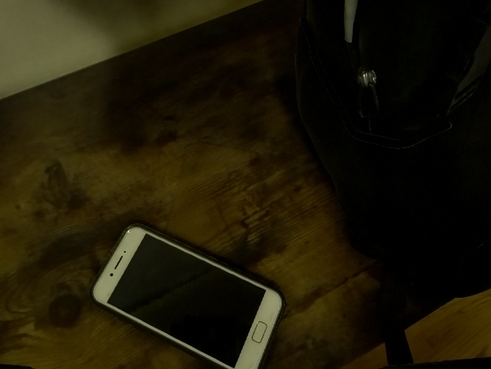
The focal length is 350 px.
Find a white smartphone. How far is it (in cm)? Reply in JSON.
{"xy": [217, 335], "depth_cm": 25.7}
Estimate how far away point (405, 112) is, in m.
0.208
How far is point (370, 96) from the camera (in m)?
0.201
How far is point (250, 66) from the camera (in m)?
0.362
